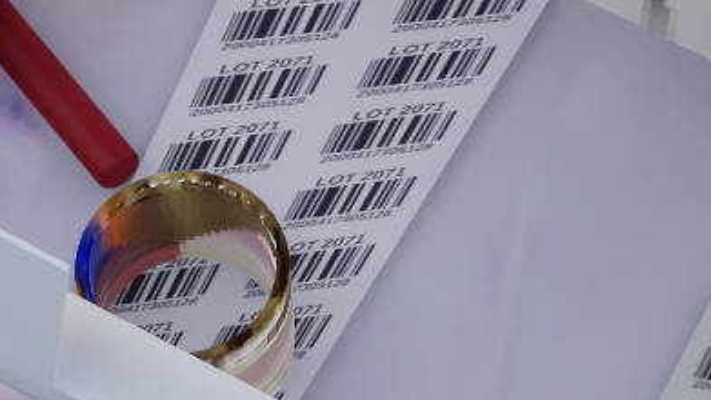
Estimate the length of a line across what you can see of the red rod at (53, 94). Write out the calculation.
Real size ≈ 1.8 cm
Edges: (36, 109), (74, 78)
Size in pixels = √((74 - 36)² + (109 - 78)²) = 49 px
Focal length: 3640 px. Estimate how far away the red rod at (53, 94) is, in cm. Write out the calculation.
Distance from the camera = focal length × real size / size in pixels = 3640 × 1.8 / 49 = 133.7 cm
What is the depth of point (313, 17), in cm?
134.9
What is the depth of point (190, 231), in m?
1.294
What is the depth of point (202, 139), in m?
1.333
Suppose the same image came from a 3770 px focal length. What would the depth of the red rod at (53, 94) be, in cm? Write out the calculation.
Distance from the camera = focal length × real size / size in pixels = 3770 × 1.8 / 49 = 138.5 cm
